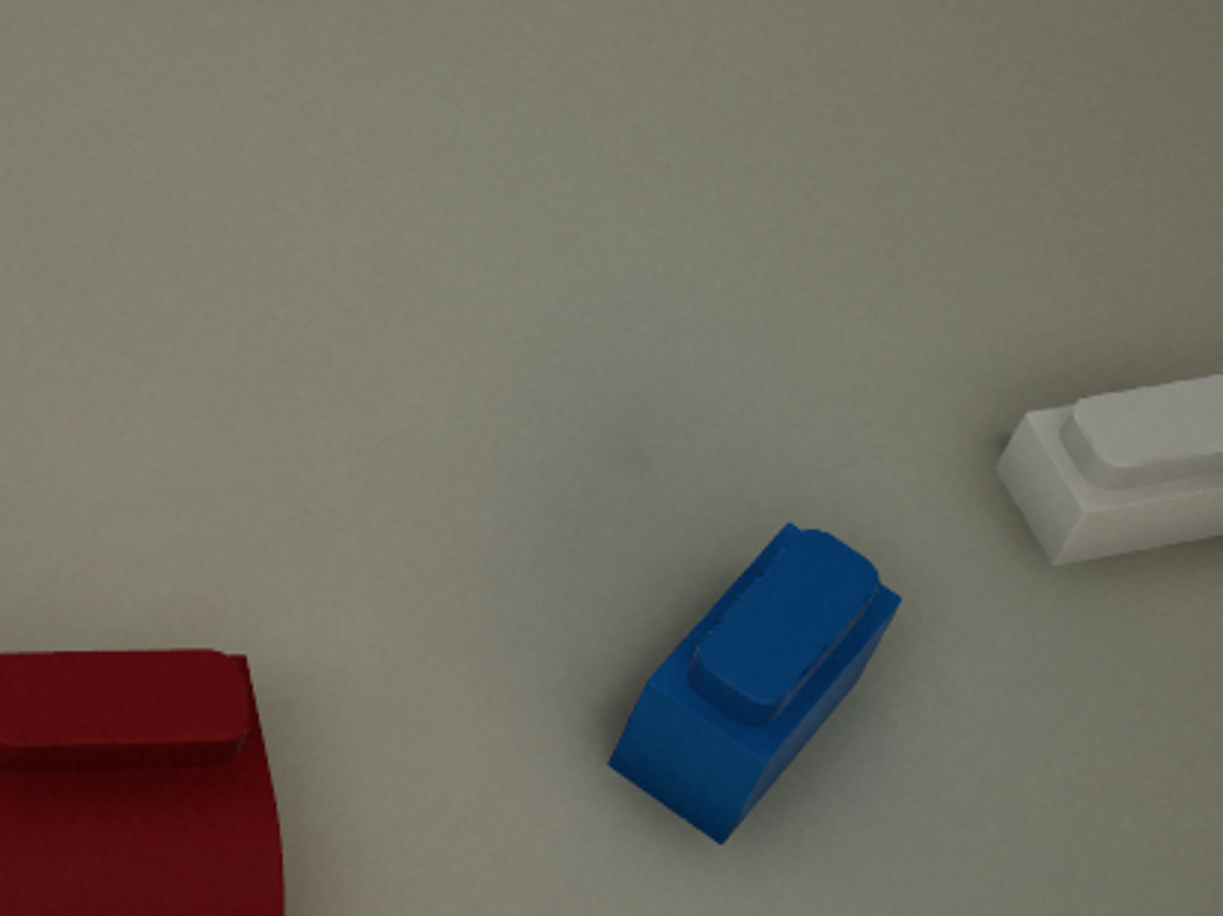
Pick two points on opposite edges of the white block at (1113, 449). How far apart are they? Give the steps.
Real size ≈ 1.9 cm
Opposite edges: (1104, 392), (1130, 549)
Size in the image = sqrt((1130 - 1104)^2 + (549 - 392)^2) = 159 px
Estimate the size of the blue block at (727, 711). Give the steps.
Real size ≈ 3.5 cm
Opposite edges: (655, 798), (859, 553)
Size in the image = sqrt((859 - 655)^2 + (798 - 553)^2) = 319 px
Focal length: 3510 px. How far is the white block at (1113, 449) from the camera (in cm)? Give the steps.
Depth = focal length * real size / size in the image = 3510 * 1.9 / 159 = 41.9 cm
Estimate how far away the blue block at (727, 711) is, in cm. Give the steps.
Depth = focal length * real size / size in the image = 3510 * 3.5 / 319 = 38.5 cm
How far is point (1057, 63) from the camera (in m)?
0.474
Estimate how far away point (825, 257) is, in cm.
44.1
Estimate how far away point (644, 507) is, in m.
0.409
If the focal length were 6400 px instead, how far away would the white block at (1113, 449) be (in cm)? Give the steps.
Depth = focal length * real size / size in the image = 6400 * 1.9 / 159 = 76.5 cm
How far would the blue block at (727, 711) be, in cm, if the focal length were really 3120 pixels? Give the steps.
Depth = focal length * real size / size in the image = 3120 * 3.5 / 319 = 34.2 cm
